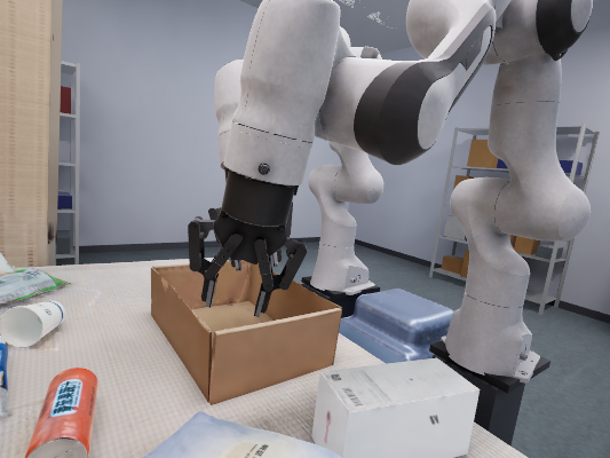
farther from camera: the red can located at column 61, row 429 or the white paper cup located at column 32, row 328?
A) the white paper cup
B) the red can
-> A) the white paper cup
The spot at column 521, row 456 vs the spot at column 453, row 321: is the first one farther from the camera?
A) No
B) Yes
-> A) No
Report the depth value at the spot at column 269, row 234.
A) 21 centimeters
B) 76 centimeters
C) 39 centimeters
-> C) 39 centimeters
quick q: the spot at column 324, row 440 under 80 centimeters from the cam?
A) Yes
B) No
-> A) Yes
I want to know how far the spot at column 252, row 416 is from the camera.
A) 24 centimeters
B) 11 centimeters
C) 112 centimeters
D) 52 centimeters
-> D) 52 centimeters
